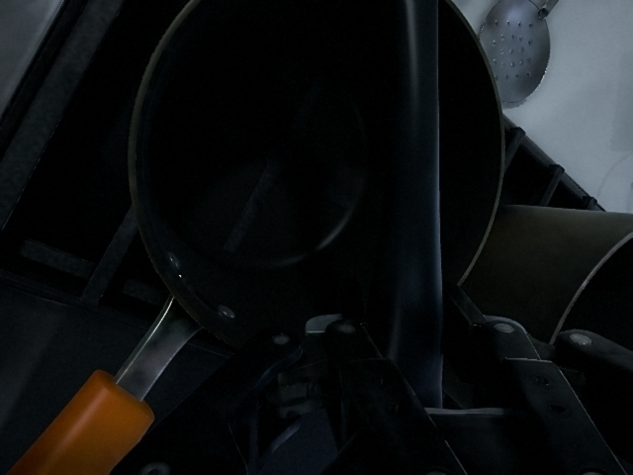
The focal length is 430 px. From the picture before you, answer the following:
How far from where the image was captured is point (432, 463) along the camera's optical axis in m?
0.071

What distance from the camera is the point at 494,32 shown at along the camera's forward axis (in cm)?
36.1

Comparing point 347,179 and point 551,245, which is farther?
point 347,179

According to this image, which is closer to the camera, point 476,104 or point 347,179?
point 476,104

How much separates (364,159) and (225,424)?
9.42 inches

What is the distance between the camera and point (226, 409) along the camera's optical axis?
90 mm

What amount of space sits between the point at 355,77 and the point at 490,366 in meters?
0.207

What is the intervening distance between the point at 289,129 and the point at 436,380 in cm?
18.2

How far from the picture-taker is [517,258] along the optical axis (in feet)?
0.882

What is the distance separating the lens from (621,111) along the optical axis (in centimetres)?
45.5

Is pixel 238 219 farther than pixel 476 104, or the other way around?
pixel 238 219

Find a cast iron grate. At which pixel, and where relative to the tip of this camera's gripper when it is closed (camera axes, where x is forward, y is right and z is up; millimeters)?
(18, 163), offset (52, -182, 62)

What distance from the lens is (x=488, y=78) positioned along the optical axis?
0.199 meters

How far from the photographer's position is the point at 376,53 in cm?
23.8

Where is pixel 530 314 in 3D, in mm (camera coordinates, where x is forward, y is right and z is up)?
(240, 119, -43)

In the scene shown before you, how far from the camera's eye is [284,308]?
0.236m

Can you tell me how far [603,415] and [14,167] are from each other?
10.57 inches

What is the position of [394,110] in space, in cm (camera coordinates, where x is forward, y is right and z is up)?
(13.5, 2.4, 4.0)
